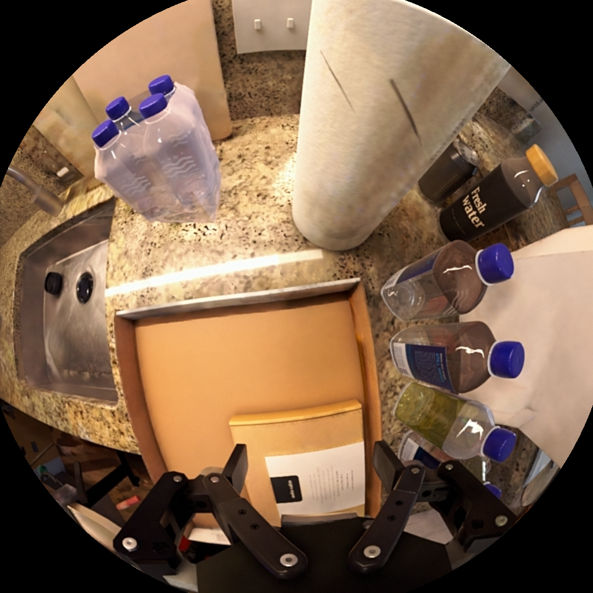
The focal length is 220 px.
the large white cylinder located at column 406, row 90 ↔ the water bottle located at column 456, row 349 distance ... 18.7cm
pixel column 78, row 234 ↔ pixel column 186, row 310 distance ... 45.4cm
pixel column 223, row 202 ↔ pixel column 223, row 216 distance ... 2.5cm
pixel column 359, row 480 ↔ pixel column 307, row 496 distance ... 7.5cm
deeper of pixel column 372, row 98 and the water bottle located at column 456, row 349 ... The water bottle located at column 456, row 349
farther item, the large white cylinder located at column 406, row 90 vs pixel column 307, row 496 ... Pixel column 307, row 496
more distant of pixel column 223, row 202 / pixel column 186, row 310 ... Pixel column 223, row 202
distance from camera to pixel column 78, row 234 ... 33.6cm
